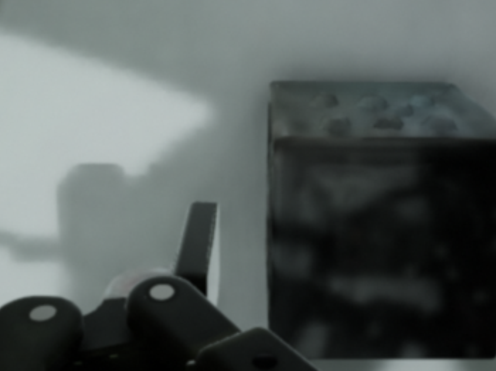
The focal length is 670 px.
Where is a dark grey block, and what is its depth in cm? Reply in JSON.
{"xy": [411, 227], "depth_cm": 14.7}
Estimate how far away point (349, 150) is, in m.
0.14
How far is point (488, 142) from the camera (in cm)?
14.2
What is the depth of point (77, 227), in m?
0.20
